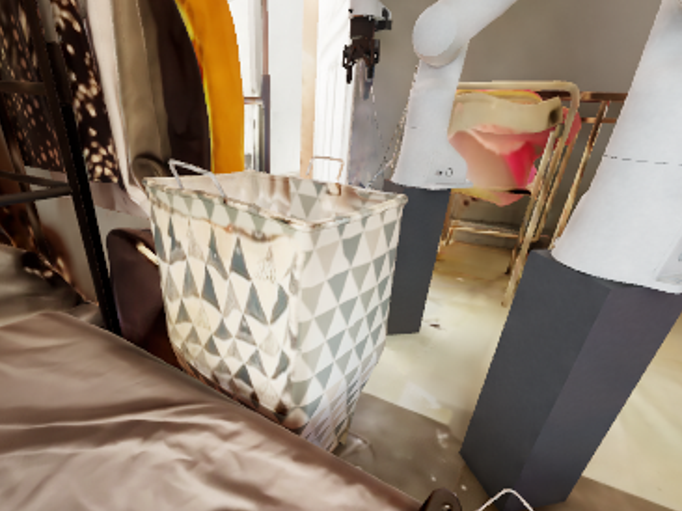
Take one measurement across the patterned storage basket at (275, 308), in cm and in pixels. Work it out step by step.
Physical size ~ 40.3 cm
Opposite edges: (162, 291), (387, 325)
Apparent size = sqrt((387 - 162)**2 + (325 - 291)**2) = 228 px
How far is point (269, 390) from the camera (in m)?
0.532
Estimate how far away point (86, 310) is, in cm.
88.0
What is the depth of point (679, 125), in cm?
40.4
